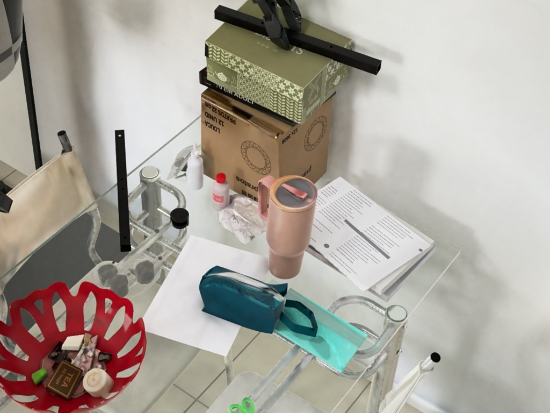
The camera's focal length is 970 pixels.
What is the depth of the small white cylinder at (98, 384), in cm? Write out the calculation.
Physical size ≈ 6.5 cm
Edge pixels: (87, 372), (109, 395)
Apparent size = √((109 − 87)² + (395 − 372)²) = 32 px
Distance = focal length × physical size / apparent size = 970 × 6.5 / 32 = 197.0 cm
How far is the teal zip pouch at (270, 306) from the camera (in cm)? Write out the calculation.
Physical size ≈ 26.1 cm
Edge pixels: (198, 288), (315, 317)
Apparent size = √((315 − 198)² + (317 − 288)²) = 121 px
Distance = focal length × physical size / apparent size = 970 × 26.1 / 121 = 209.2 cm
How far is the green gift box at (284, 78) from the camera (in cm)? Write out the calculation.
Physical size ≈ 30.1 cm
Edge pixels: (204, 47), (329, 96)
Apparent size = √((329 − 204)² + (96 − 47)²) = 134 px
Distance = focal length × physical size / apparent size = 970 × 30.1 / 134 = 217.9 cm
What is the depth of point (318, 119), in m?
2.306
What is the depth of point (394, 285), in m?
2.211
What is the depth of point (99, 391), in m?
1.940
